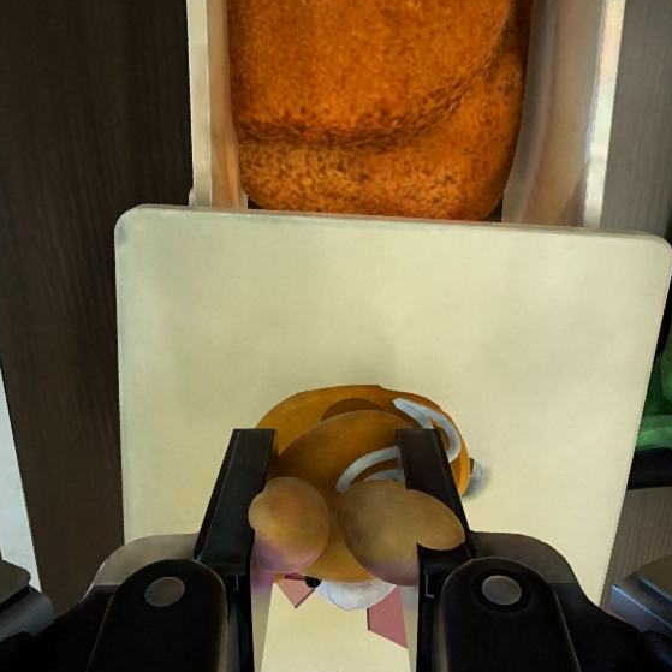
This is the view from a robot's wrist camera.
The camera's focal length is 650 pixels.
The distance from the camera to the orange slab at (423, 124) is 0.217 metres.
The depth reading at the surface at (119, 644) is 0.061 metres.
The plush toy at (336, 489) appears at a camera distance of 0.104 metres.
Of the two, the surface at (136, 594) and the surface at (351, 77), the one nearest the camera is the surface at (136, 594).
